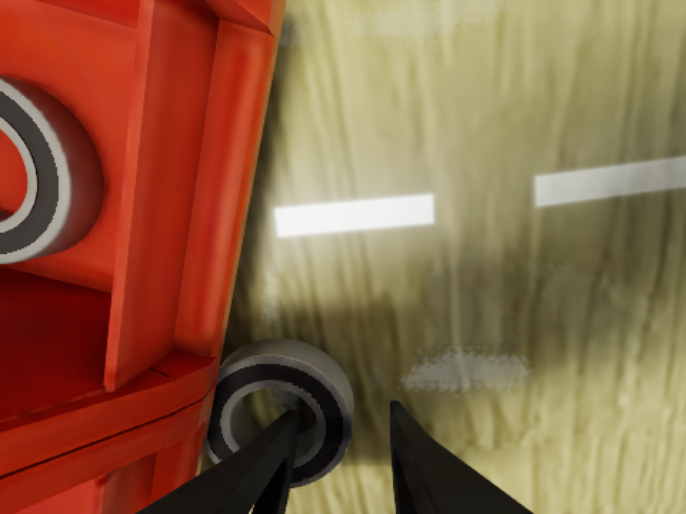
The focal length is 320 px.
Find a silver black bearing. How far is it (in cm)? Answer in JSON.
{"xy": [5, 103], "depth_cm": 8.5}
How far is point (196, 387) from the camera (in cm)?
8.9
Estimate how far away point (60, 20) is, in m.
0.092
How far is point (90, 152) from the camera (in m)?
0.096
